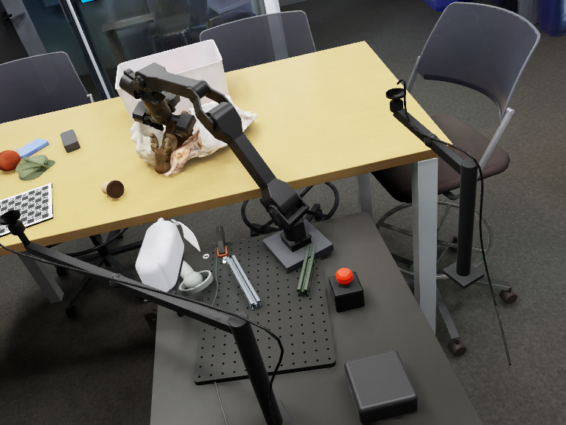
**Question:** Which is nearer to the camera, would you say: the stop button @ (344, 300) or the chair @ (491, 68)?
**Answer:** The stop button.

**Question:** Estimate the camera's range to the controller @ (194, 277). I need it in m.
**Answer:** 1.28 meters.

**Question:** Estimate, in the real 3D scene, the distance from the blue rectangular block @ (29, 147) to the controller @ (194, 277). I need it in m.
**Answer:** 0.97 meters.

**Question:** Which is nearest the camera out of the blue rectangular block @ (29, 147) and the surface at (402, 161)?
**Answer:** The surface at (402, 161).

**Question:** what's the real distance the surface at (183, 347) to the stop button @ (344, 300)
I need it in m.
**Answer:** 0.39 meters.

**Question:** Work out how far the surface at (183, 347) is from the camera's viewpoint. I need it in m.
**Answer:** 1.14 meters.

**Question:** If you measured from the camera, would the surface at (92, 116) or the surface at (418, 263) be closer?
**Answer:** The surface at (418, 263).

